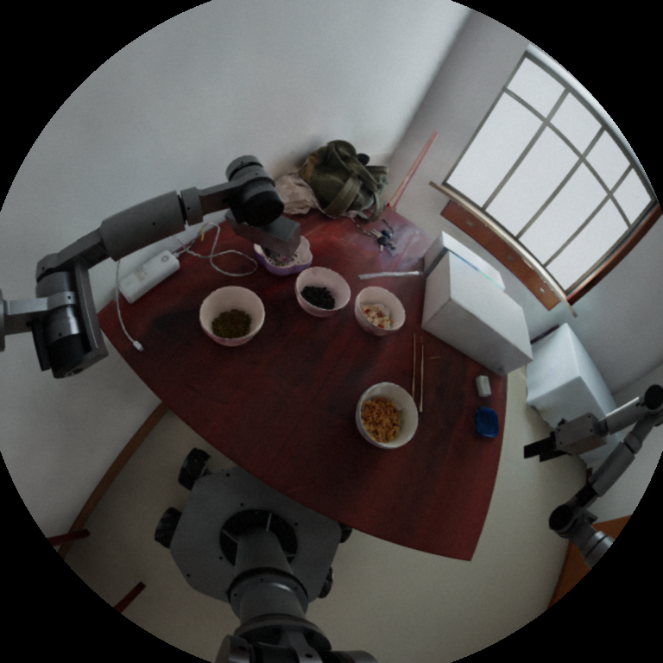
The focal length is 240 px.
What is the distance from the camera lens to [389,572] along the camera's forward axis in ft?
2.551

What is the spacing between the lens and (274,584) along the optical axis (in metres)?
0.236

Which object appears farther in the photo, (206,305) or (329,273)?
(329,273)

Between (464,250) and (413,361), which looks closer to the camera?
(413,361)

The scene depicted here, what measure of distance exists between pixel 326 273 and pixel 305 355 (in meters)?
0.200

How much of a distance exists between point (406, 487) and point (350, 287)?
1.598ft

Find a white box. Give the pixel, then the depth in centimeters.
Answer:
(455, 317), 55.0 centimeters

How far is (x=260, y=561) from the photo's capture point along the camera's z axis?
30.8 cm

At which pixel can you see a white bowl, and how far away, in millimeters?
(338, 293), 557 millimeters

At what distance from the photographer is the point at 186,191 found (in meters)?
0.207

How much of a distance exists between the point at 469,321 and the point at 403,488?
416mm

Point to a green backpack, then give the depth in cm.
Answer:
[339, 180], 72.6 cm

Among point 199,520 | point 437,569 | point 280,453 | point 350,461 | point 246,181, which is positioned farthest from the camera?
point 437,569

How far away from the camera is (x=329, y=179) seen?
0.721 m

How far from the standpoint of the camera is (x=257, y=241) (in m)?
0.459

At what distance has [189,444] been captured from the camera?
2.893 ft

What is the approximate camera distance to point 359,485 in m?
0.372

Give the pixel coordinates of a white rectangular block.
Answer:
(156,267)

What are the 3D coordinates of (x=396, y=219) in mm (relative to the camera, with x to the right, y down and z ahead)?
(279, -479, 940)

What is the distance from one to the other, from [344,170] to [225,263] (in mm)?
543

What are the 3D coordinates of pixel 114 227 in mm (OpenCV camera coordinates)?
(-229, -110, 166)
